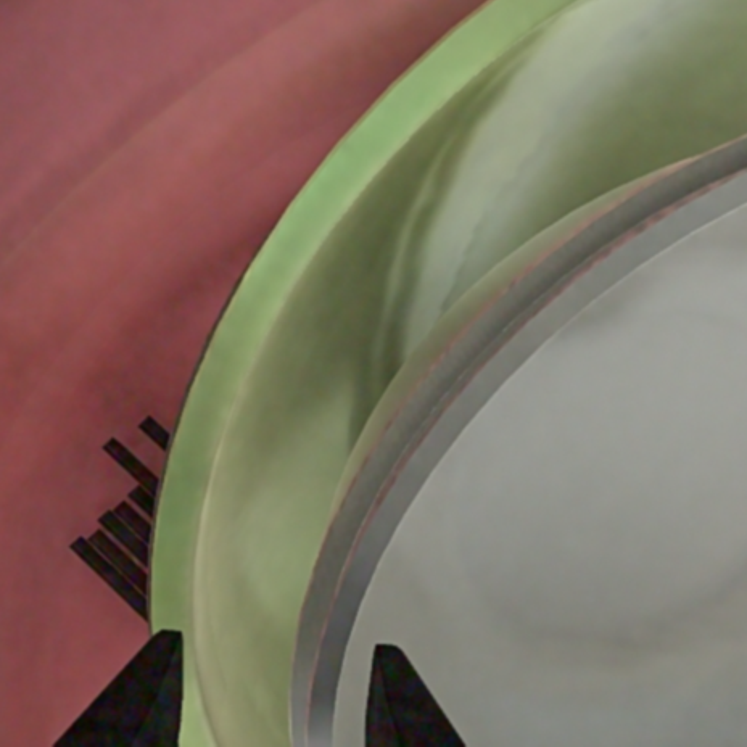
<question>Along the tool's pointing axis, how far past the tip is the bowl at pixel x=530, y=279? Answer in cm. Leave out the unit.</question>
<answer>1.3</answer>
<question>Along the tool's pointing axis, how far past the tip is the spot at pixel x=680, y=676? Answer in cm. Leave out the unit.</question>
<answer>6.3</answer>
<question>Along the tool's pointing axis, how far past the tip is the spot at pixel x=372, y=76? Answer in cm. Leave out the unit.</question>
<answer>5.8</answer>
<question>You're looking through the wrist camera. How would you move to aim straight at the spot at pixel x=680, y=676? Answer in cm. Leave out the unit. Positive means right and up.</question>
<answer>(8.7, -6.2)</answer>
